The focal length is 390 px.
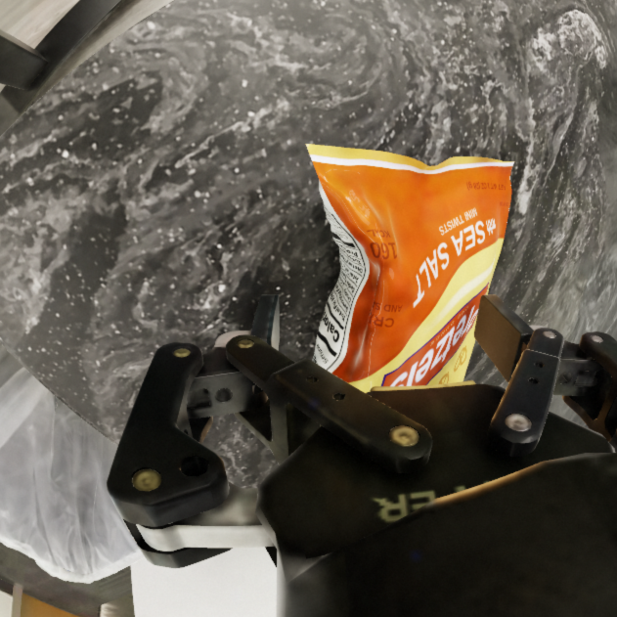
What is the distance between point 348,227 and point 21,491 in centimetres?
61.8

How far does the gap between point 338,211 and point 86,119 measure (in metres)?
0.097

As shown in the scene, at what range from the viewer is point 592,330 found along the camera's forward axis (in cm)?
27.7

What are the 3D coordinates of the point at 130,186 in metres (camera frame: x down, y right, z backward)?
(-0.042, -0.067, -0.127)

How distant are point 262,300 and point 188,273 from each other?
0.032m

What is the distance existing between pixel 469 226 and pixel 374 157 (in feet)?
0.179

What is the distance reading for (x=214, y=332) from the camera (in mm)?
162

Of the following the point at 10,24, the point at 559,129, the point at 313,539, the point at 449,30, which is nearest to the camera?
the point at 313,539

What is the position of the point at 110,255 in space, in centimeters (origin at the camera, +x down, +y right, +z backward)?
(-1.8, -7.6, -13.5)

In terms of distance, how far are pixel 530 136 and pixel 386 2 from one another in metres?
0.112

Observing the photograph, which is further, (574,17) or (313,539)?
(574,17)

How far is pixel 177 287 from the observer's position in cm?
14.9

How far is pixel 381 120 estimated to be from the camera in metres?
0.146

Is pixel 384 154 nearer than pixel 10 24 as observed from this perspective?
Yes

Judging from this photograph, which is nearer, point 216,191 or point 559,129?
point 216,191

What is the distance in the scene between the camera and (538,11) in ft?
0.468

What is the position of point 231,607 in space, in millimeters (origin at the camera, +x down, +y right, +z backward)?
(545, -146, -547)

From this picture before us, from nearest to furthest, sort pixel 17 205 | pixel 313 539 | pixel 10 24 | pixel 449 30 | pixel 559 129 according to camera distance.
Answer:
pixel 313 539 < pixel 17 205 < pixel 449 30 < pixel 559 129 < pixel 10 24

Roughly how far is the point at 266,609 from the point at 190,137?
69.7 cm

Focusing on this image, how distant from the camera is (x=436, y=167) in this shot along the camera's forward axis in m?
0.132

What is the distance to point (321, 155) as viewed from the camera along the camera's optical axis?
109 millimetres

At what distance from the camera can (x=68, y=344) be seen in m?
0.143

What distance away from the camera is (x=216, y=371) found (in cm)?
11.0
